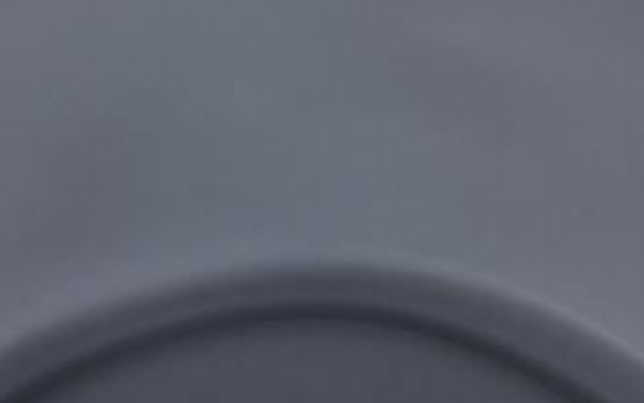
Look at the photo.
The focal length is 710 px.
Taking depth into account, the spot at (x=637, y=125) and the spot at (x=576, y=81) are 0.010 metres apart.
The distance between the camera and the spot at (x=576, y=81) comes out to 0.100 metres.
The distance of the spot at (x=455, y=201) from the spot at (x=488, y=104) is about 0.020 metres.
